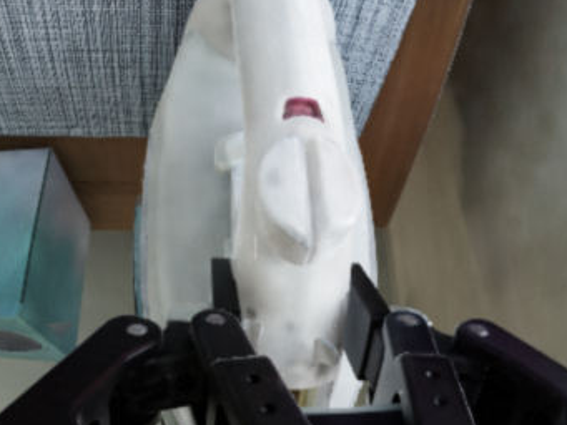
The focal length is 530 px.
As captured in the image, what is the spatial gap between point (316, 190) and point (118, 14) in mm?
184

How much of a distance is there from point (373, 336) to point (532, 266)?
0.266 m

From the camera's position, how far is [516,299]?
37.7 cm

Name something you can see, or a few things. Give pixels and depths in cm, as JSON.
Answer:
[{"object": "teal tissue box", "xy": [29, 246], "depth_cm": 30.8}]

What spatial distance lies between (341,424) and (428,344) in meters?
0.036

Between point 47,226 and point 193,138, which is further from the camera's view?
point 47,226

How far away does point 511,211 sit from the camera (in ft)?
1.273

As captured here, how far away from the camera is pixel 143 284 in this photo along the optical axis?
213mm

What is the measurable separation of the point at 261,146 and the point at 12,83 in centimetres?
22.4

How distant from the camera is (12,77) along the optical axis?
285 millimetres

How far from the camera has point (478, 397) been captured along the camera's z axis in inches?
5.35

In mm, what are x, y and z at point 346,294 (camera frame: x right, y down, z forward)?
(19, 24, 153)

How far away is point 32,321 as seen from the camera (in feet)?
0.993

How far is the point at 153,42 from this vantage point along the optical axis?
0.904 feet

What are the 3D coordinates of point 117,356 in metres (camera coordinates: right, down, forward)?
(-0.034, 0.030, 0.102)

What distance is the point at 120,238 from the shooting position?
29.80 inches
